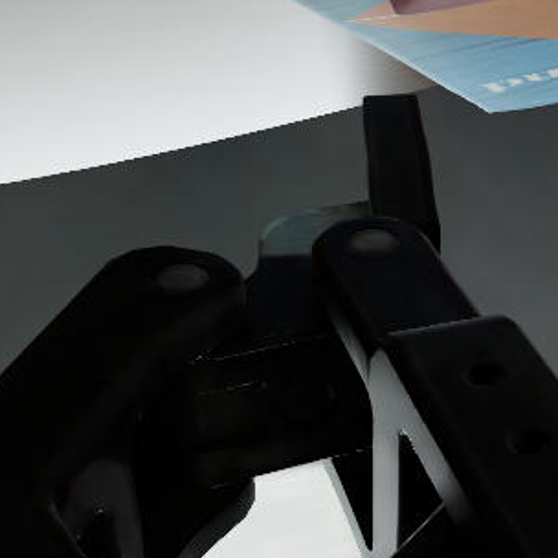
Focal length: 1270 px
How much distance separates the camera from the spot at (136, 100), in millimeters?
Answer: 441 mm
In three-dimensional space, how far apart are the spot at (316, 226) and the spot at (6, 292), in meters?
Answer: 1.935 m
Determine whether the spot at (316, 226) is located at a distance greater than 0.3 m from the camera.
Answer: Nope
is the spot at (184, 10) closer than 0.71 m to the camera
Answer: Yep
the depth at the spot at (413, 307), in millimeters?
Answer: 111 mm
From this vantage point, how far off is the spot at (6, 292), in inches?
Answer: 79.7 in
